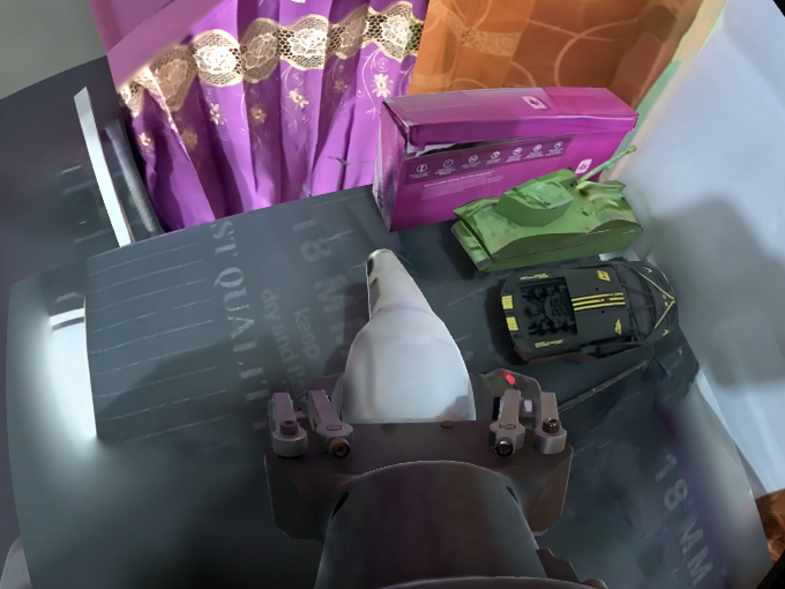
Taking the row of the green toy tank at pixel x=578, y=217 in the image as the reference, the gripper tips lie below it.
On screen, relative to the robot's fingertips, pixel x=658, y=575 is lower.
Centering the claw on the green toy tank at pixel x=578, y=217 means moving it 16 centimeters to the right and 10 centimeters up.
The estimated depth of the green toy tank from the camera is 34 centimeters.
